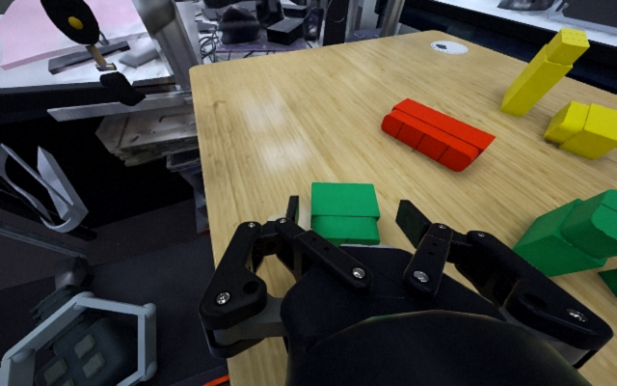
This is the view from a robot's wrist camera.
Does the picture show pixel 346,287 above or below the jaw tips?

below

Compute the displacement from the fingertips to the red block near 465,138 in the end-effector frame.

157 millimeters right; 47 millimeters up; 89 millimeters forward

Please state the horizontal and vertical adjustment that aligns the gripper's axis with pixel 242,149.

134 millimeters left; 29 millimeters up

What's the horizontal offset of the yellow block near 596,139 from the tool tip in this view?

336 millimeters right

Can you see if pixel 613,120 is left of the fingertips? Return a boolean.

false

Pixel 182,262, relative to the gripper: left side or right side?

left

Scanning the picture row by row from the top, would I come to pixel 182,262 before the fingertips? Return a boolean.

false

